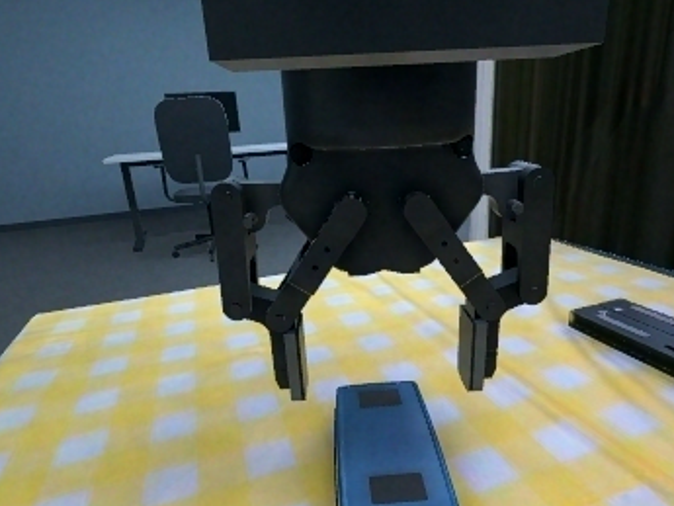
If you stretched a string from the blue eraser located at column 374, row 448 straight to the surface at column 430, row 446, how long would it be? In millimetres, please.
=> 30
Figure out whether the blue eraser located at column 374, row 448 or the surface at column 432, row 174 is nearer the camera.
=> surface at column 432, row 174
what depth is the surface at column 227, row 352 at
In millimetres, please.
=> 390
